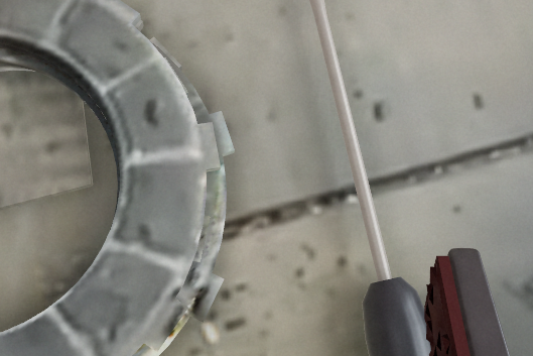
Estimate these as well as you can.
aligned with the dark handled thin screwdriver @ <389, 300> within 30 mm? Yes or no?
=> No.
What advance is still needed to bring the fingertips level with the dark handled thin screwdriver @ <389, 300>, in mm? Leave out the unit.
=> 17
For alignment with the spot at <125, 16>, what lateral step should the arm take, in mm?
=> left 25
How far does the hand need to go straight ahead to be even with the spot at <125, 16>, in mm? Leave out the unit.
=> 69
